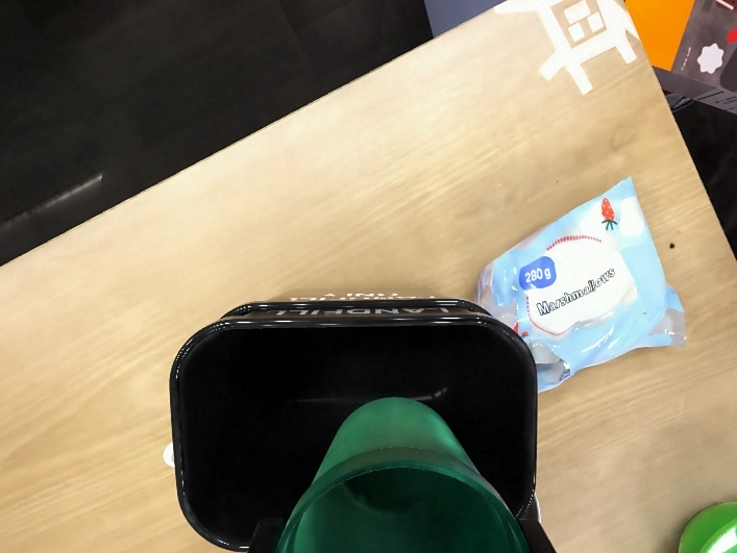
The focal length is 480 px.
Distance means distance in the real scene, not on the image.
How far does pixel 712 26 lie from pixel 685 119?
0.702m

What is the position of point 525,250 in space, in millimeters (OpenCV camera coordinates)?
(129, -21, 387)

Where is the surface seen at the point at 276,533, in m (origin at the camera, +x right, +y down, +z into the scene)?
(-0.027, 0.075, 0.140)

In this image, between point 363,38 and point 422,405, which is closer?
point 422,405

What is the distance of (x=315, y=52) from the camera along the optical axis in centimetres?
115.6

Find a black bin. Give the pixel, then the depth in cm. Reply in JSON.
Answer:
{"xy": [329, 296], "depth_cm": 36.4}

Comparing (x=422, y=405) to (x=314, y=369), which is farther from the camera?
(x=314, y=369)

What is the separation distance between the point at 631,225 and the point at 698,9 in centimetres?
37.3

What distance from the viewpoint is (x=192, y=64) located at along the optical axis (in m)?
1.163

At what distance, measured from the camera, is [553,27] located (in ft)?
1.429

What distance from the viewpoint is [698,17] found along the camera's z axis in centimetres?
56.9

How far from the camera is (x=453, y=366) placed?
0.404 m

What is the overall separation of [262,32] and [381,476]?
1.185 metres

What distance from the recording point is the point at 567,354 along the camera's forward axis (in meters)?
0.398

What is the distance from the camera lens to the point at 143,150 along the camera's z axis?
1184 mm

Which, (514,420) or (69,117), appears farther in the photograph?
(69,117)

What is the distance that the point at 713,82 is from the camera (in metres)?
0.576

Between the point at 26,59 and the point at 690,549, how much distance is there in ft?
5.089
